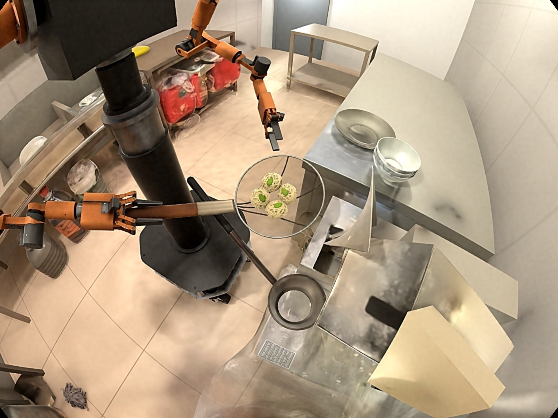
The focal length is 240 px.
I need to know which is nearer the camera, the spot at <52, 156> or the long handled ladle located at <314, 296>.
The long handled ladle located at <314, 296>
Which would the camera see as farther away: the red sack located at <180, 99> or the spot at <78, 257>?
The red sack located at <180, 99>
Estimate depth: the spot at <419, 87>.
1.34 meters
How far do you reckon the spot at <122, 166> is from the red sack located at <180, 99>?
0.81 meters
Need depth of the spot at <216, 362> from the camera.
1.06 meters
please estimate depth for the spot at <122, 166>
1.80 meters
